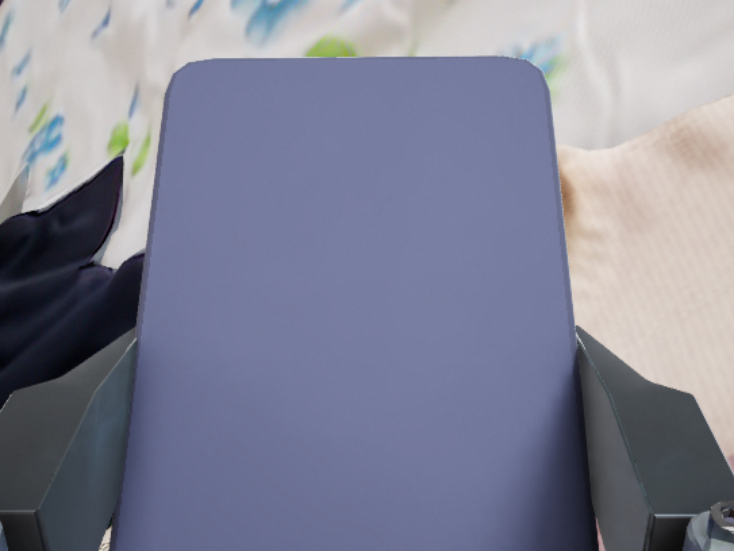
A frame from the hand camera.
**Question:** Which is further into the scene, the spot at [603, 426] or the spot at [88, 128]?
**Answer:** spot at [88, 128]

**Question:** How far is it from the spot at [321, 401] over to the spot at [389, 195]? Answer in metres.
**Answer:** 0.041

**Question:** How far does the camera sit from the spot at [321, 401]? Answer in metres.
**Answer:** 0.146

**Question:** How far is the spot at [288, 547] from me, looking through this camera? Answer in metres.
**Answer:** 0.136

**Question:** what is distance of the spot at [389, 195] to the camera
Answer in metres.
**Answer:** 0.163

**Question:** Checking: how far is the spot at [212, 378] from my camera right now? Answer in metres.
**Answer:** 0.149

